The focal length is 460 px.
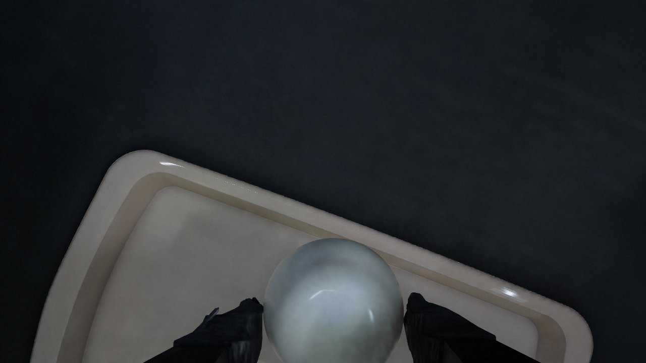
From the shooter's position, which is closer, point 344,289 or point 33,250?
point 344,289

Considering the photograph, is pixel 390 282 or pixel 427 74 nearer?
pixel 390 282

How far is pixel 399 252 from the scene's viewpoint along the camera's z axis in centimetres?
19.1

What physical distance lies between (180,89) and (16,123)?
0.074m

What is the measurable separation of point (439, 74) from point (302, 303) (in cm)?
13.0

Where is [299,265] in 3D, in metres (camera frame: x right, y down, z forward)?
(-0.006, 0.021, 0.118)

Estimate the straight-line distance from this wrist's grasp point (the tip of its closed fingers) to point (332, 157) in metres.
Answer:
0.084

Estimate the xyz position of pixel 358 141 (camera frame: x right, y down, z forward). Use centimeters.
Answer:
(1.5, -1.7, 20.2)

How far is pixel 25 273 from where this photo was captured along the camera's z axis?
0.206 metres

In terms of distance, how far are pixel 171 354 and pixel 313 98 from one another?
13.1 centimetres

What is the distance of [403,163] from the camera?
0.202 metres

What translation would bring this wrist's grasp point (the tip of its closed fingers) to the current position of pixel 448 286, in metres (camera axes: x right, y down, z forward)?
(0.052, 0.009, 0.068)

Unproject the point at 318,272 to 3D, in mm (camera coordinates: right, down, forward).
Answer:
(-1, 22, 112)

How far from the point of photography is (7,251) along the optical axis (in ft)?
0.674

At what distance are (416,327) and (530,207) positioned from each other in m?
0.113

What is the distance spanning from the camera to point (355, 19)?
199 mm

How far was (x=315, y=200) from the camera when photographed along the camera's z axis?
20.3cm

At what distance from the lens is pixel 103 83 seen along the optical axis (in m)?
0.202

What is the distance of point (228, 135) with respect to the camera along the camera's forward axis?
0.202m

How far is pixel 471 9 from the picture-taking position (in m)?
0.198

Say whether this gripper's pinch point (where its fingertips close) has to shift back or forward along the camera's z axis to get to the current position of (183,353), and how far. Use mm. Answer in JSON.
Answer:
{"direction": "back", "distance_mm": 36}

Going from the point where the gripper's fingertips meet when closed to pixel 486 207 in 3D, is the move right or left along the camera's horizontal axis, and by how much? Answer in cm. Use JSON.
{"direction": "right", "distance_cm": 6.9}

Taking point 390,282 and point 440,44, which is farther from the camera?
point 440,44

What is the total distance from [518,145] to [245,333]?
0.148m

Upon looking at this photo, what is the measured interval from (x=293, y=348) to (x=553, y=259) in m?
0.144
